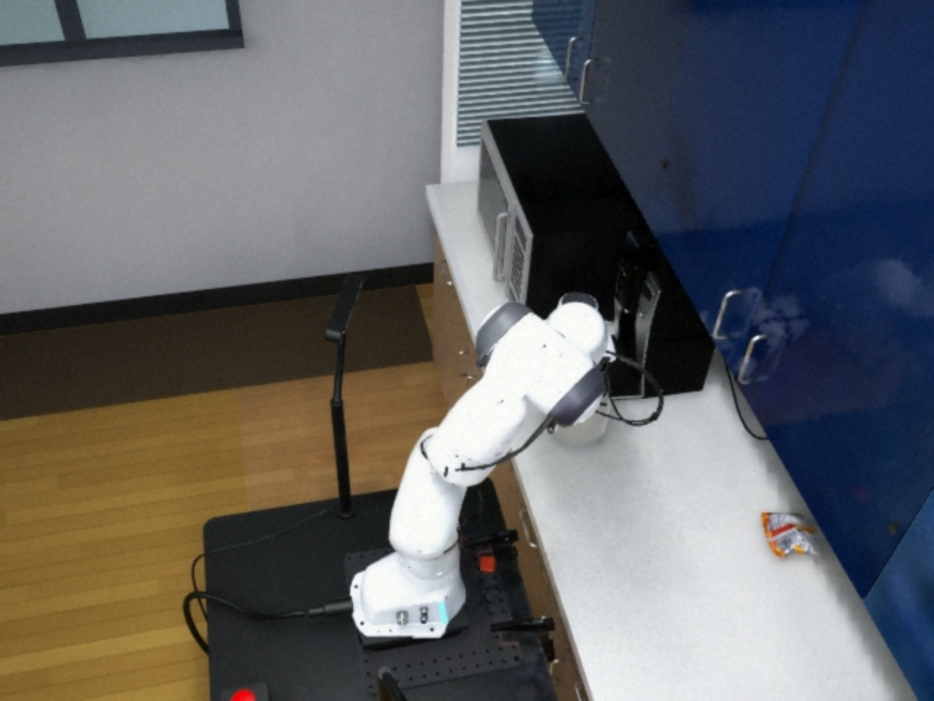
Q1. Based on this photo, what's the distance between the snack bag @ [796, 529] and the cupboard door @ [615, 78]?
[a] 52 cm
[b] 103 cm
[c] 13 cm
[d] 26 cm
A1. b

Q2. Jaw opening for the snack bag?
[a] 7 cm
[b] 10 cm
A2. b

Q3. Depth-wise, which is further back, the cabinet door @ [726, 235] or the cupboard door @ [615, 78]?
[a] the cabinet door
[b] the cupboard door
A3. b

